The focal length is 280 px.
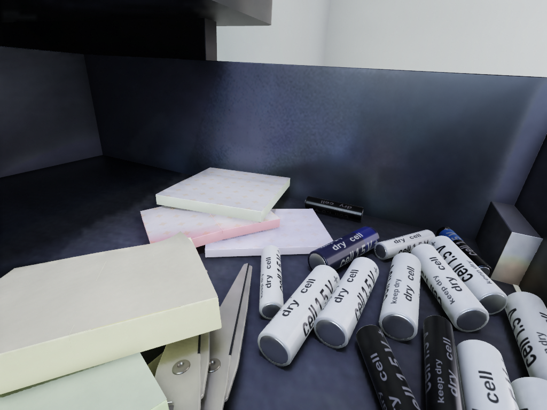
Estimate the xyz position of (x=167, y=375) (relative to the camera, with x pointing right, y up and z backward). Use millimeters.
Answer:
(-30, -48, -79)

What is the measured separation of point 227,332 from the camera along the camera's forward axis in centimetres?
10.1

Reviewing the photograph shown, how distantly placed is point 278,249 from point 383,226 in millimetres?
94

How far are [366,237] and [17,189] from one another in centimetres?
26.7

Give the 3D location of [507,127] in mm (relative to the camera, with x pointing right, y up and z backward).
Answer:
(138, 46, -167)

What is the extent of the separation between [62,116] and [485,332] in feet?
1.208

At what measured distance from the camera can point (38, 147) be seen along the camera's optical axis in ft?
0.879

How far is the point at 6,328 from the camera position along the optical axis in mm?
76

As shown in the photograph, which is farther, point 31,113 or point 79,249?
point 31,113

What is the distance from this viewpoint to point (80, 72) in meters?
0.287

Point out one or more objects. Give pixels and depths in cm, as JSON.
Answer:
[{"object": "small black battery", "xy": [438, 368], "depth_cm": 9.4}, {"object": "pale yellow notepad", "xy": [48, 319], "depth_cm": 7.8}, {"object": "white battery", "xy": [325, 281], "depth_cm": 12.5}, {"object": "pink notepad", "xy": [167, 221], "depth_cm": 17.3}, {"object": "white patterned notepad", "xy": [204, 195], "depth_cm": 19.1}]

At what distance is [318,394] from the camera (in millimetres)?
94

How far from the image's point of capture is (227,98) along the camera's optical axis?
237 millimetres

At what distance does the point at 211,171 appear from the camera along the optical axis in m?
0.244

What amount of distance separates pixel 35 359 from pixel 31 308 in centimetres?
2.5

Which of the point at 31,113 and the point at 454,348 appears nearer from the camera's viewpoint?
the point at 454,348

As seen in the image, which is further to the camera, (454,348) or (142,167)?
(142,167)

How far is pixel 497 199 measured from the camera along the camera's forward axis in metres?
0.182
